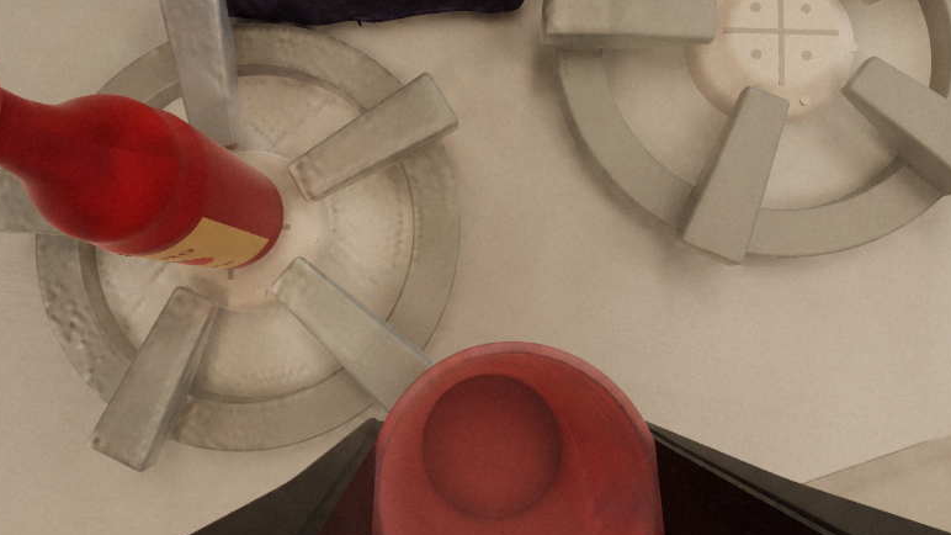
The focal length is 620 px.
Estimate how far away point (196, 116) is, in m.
0.179
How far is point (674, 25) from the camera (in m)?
0.175
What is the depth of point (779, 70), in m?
0.180
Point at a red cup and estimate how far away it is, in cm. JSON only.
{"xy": [457, 531], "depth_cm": 12.1}
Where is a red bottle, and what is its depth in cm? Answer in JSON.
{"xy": [207, 212], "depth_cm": 13.0}
